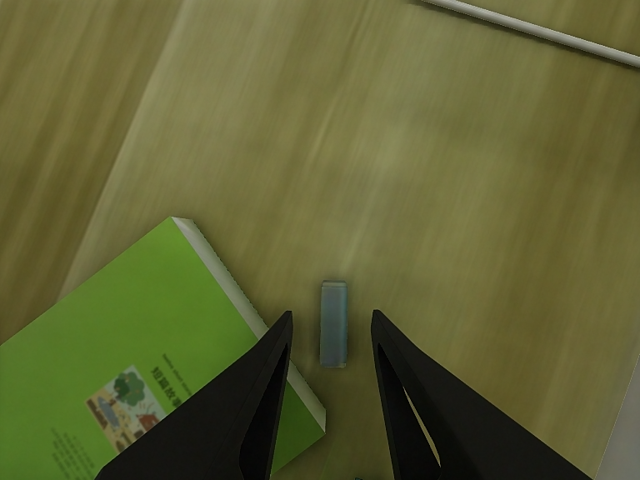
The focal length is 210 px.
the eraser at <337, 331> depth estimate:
12.6 cm
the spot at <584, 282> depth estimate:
13.1 cm
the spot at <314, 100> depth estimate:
14.1 cm
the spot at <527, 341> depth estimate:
13.1 cm
